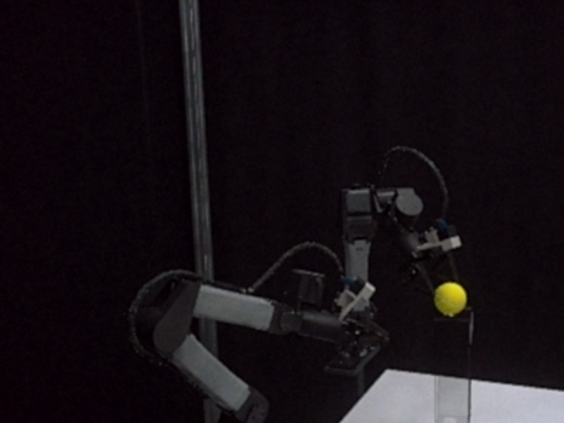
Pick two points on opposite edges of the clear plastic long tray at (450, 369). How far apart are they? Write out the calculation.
Real span ≈ 7.7 cm
Endpoints: (434, 369), (471, 369)
Span in the image = 471 − 434 = 37 px
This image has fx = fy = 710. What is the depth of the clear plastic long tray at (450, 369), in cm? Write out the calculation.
Distance from the camera = focal length × real span ÷ span in the image = 710 × 7.7 ÷ 37 = 147.8 cm
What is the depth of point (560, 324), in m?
2.607
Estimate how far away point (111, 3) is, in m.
2.280
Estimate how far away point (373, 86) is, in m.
2.520
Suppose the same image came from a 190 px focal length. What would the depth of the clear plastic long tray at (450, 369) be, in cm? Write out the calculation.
Distance from the camera = focal length × real span ÷ span in the image = 190 × 7.7 ÷ 37 = 39.5 cm
